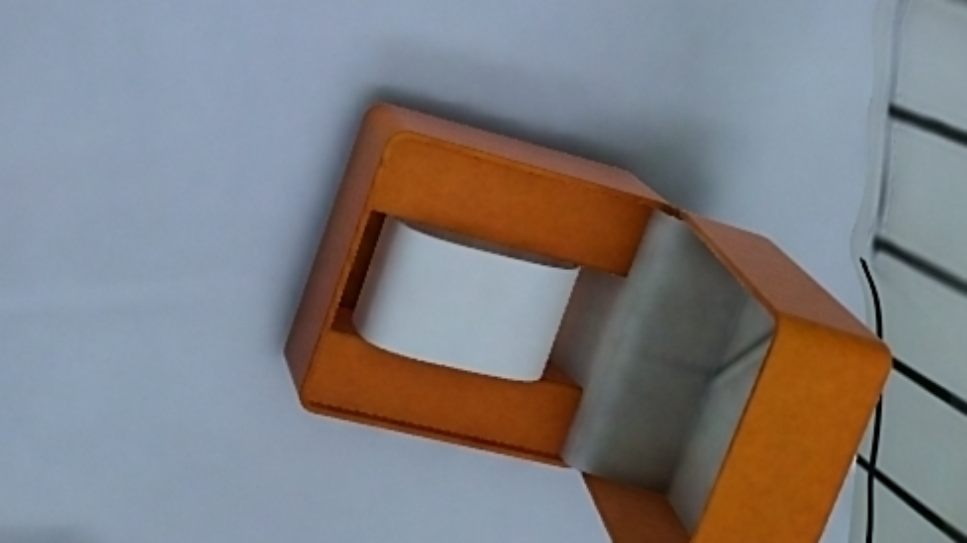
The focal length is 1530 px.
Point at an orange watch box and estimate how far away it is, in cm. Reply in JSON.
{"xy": [732, 444], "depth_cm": 43.4}
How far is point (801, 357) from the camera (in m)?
0.430
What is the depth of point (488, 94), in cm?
54.5
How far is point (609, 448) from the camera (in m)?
0.539
